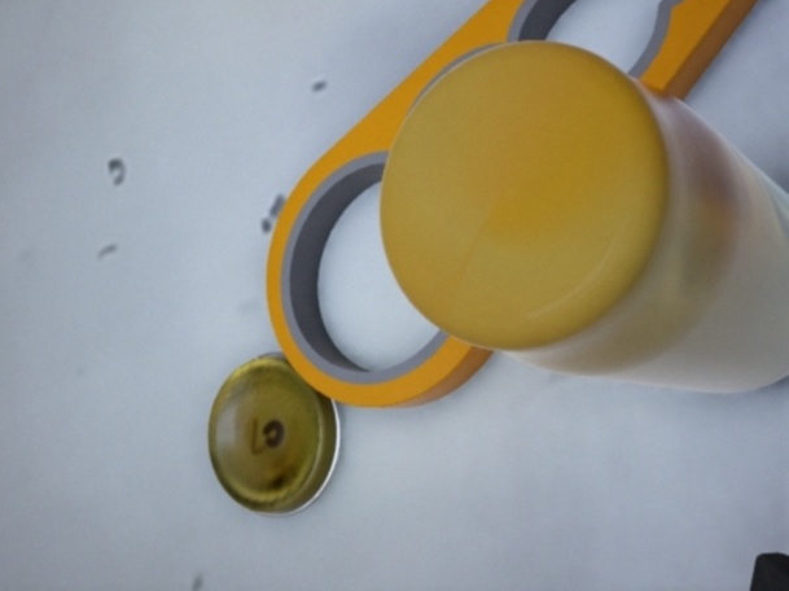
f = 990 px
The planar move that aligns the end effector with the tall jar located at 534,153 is 0.028 m right and 0.034 m up.
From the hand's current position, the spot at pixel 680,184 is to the right.
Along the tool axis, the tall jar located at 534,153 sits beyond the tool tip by 0.063 m.
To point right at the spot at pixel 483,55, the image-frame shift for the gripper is up.
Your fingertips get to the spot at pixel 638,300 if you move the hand 0.043 m right, 0.014 m up and 0.051 m forward.
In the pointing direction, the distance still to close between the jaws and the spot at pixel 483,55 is 0.078 m.
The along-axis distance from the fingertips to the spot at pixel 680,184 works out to 0.057 m.
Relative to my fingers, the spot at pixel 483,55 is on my right.
